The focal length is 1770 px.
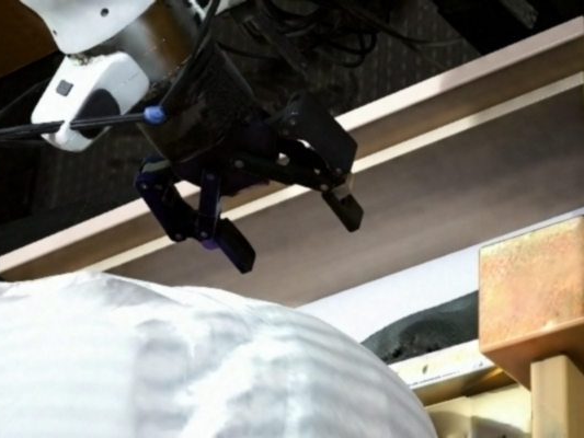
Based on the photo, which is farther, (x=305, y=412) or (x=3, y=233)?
(x=3, y=233)

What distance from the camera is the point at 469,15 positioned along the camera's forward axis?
6.045ft

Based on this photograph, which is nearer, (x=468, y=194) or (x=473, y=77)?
(x=473, y=77)

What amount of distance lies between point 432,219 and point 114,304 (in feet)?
2.300

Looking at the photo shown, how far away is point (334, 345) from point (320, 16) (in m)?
1.018

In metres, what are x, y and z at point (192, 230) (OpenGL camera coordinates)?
(-0.069, -0.008, -1.234)

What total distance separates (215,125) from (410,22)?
4.891ft

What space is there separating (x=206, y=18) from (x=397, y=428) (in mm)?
369

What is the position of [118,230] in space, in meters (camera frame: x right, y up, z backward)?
(-0.153, -0.010, -1.564)

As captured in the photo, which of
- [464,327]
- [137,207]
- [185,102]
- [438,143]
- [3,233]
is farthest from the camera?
[3,233]

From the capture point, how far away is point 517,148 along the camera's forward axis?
141.9 cm

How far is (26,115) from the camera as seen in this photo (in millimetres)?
3099

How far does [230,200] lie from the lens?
1.519 metres

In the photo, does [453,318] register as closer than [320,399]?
No

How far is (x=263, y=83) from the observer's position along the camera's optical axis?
273.9 cm

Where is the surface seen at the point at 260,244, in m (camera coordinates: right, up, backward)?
(-0.028, -0.023, -1.552)

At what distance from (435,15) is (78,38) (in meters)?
1.519

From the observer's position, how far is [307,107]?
1151mm

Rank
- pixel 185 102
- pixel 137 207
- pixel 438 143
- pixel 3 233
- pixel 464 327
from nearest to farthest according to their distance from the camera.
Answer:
pixel 185 102, pixel 464 327, pixel 438 143, pixel 137 207, pixel 3 233

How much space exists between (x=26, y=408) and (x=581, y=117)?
0.708 metres

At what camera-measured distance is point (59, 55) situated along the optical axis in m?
3.128

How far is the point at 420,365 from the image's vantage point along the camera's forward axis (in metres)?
0.985

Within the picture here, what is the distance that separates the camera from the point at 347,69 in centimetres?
263.4
